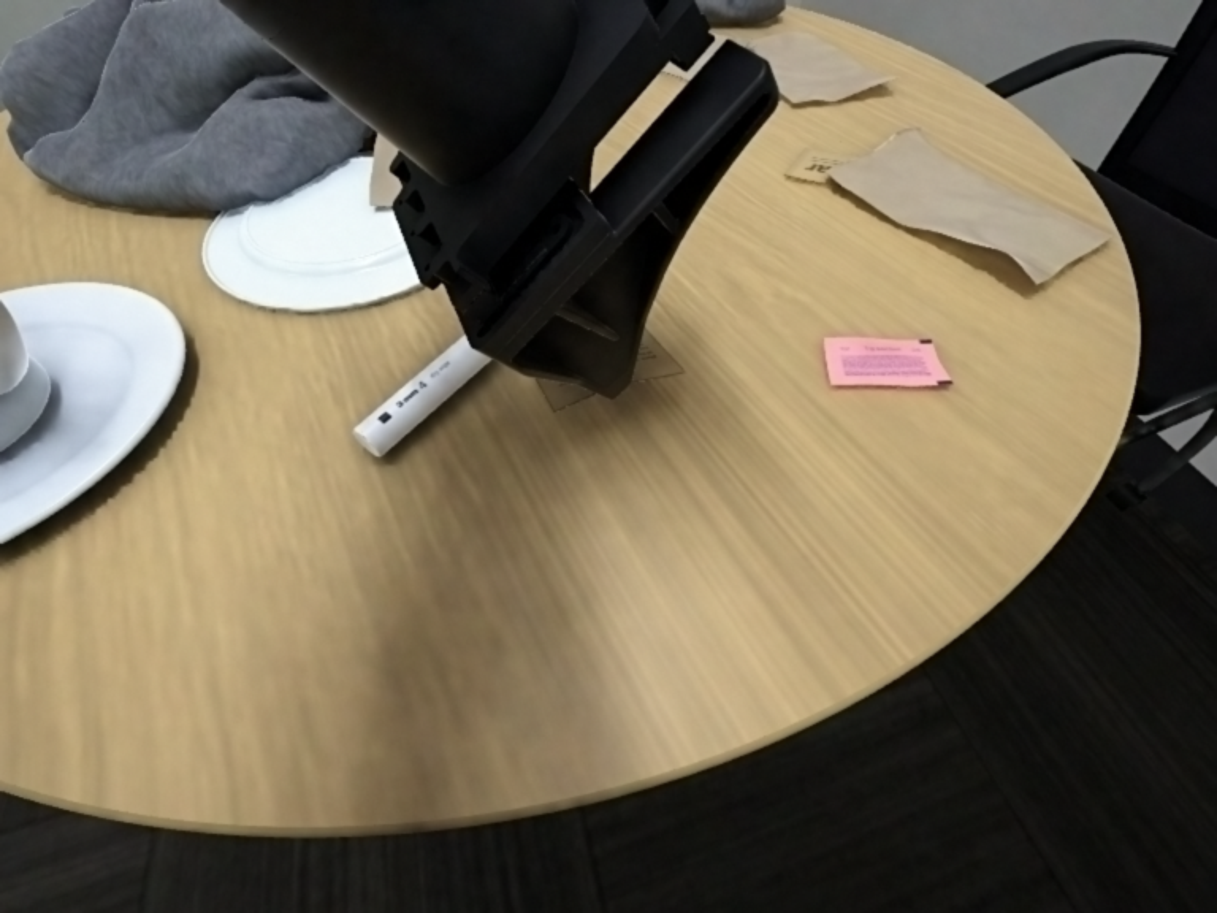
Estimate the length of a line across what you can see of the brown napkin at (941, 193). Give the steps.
True span ≈ 15.9 cm
Edge pixels: (867, 152), (1067, 264)
Span in the image = √((1067 − 867)² + (264 − 152)²) = 229 px
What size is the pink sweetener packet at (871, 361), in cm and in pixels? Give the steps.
True span ≈ 5.9 cm
Edge pixels: (825, 360), (941, 363)
Span in the image = √((941 − 825)² + (363 − 360)²) = 116 px
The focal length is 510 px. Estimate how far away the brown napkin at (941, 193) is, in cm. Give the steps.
Depth = focal length × true span / span in the image = 510 × 15.9 / 229 = 35.4 cm
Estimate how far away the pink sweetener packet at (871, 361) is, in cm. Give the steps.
Depth = focal length × true span / span in the image = 510 × 5.9 / 116 = 25.9 cm
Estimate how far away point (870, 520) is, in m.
0.219
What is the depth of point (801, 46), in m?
0.520
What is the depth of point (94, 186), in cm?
35.1
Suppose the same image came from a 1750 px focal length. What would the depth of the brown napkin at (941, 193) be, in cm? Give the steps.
Depth = focal length × true span / span in the image = 1750 × 15.9 / 229 = 121.5 cm
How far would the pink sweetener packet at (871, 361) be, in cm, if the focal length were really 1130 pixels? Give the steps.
Depth = focal length × true span / span in the image = 1130 × 5.9 / 116 = 57.5 cm
